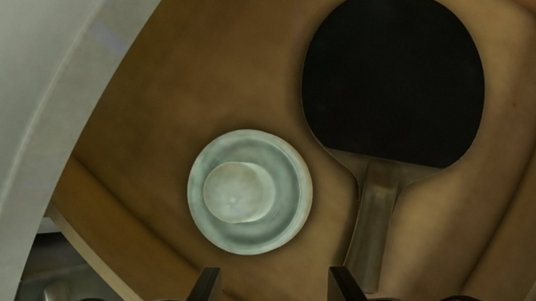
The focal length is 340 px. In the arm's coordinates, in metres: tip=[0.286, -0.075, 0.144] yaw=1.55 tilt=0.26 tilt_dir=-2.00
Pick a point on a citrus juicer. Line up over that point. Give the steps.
Citrus juicer: at (238, 207)
Going straight down, the gripper lands at: (315, 238)
Offset right in the image ≈ -0.044 m
Offset up in the image ≈ 0.028 m
Image right, in the arm's axes = (cos(yaw), sin(yaw)) = (cos(1.55), sin(1.55)) = (0.021, 1.000)
Image up, in the arm's axes = (-sin(yaw), cos(yaw)) = (-1.000, 0.021)
Move = offset right × image right + offset up × image up = -0.044 × (0.021, 1.000) + 0.028 × (-1.000, 0.021) = (-0.029, -0.043) m
New position = tip + move = (0.286, -0.075) + (-0.029, -0.043) = (0.257, -0.118) m
Length of the move = √((-0.029)² + (-0.043)²) = 0.052 m
Lined up before moving (within 0.02 m)? 0.052 ≥ 0.02, so no
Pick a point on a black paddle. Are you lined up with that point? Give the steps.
Black paddle: at (412, 74)
Going straight down, the gripper lands at: (315, 238)
Offset right in the image ≈ 0.082 m
Offset up in the image ≈ 0.127 m
Image right, in the arm's axes = (cos(yaw), sin(yaw)) = (cos(1.55), sin(1.55)) = (0.021, 1.000)
Image up, in the arm's axes = (-sin(yaw), cos(yaw)) = (-1.000, 0.021)
Move = offset right × image right + offset up × image up = 0.082 × (0.021, 1.000) + 0.127 × (-1.000, 0.021) = (-0.125, 0.085) m
New position = tip + move = (0.286, -0.075) + (-0.125, 0.085) = (0.161, 0.010) m
Length of the move = √((-0.125)² + 0.085²) = 0.151 m
Lined up (within 0.02 m)? 0.151 ≥ 0.02, so no
